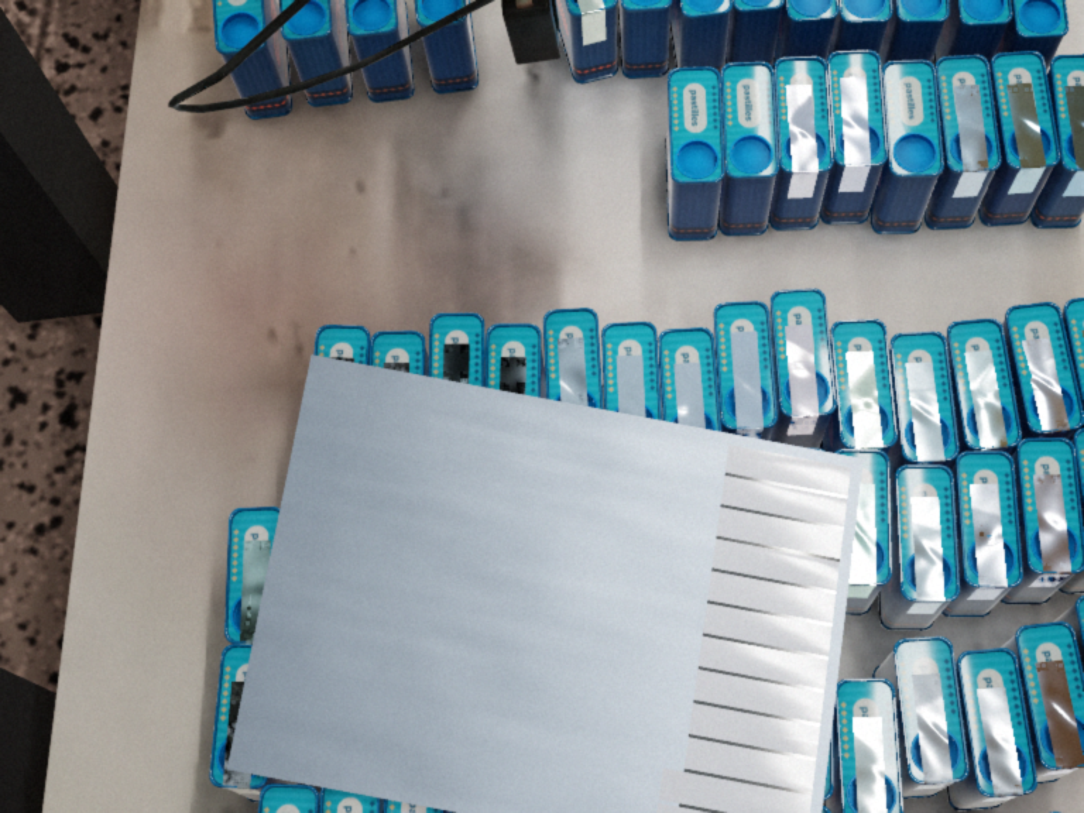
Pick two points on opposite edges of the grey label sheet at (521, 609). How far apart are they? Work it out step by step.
Physical size: about 33.6 cm
Edges: (269, 562), (838, 668)
Size in pixels = sqrt((838 - 269)^2 + (668 - 562)^2) = 579 px
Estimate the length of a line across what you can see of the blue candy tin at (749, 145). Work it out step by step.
Physical size: about 11.9 cm
Edges: (747, 235), (751, 62)
Size in pixels = sqrt((751 - 747)^2 + (235 - 62)^2) = 173 px
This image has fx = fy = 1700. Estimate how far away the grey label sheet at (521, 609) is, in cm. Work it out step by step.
Depth = focal length * physical size / size in pixels = 1700 * 33.6 / 579 = 98.7 cm
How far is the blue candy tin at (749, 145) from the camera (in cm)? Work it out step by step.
Depth = focal length * physical size / size in pixels = 1700 * 11.9 / 173 = 116.9 cm
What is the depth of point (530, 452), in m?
1.02
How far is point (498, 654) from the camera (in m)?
0.98
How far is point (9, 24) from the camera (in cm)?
156.7
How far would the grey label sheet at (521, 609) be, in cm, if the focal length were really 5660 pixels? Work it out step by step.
Depth = focal length * physical size / size in pixels = 5660 * 33.6 / 579 = 328.5 cm
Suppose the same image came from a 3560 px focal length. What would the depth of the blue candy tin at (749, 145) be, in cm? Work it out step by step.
Depth = focal length * physical size / size in pixels = 3560 * 11.9 / 173 = 244.9 cm
